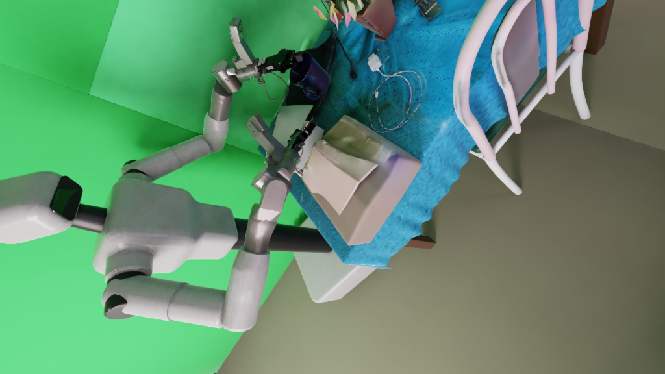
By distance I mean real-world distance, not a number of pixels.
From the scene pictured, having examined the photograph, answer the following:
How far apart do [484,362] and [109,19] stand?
1.864 m

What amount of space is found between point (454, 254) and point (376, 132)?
821 millimetres

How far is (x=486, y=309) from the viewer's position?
42.83 inches

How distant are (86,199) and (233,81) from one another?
78.8cm

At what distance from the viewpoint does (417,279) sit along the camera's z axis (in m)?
1.309

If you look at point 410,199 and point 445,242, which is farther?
point 445,242

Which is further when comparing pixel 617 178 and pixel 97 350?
pixel 97 350

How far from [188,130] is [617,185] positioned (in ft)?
5.553

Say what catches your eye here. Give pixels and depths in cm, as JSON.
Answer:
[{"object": "beige box", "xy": [378, 175], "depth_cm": 61.5}, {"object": "dark mug", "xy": [304, 71], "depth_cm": 79.3}, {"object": "black remote control", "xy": [428, 6], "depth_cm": 72.1}]

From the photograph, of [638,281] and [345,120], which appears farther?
[638,281]

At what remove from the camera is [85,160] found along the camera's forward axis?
0.914 m

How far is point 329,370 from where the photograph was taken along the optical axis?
5.053 ft

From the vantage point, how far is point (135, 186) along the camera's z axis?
76.2cm

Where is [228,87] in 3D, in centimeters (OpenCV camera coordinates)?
(-34.6, -33.1, 81.6)

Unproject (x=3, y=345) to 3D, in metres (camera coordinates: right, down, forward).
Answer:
(-1.507, 0.728, 1.127)

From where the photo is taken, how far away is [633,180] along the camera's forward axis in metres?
0.889

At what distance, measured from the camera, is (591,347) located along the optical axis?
0.869 meters

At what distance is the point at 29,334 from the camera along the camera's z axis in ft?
3.812
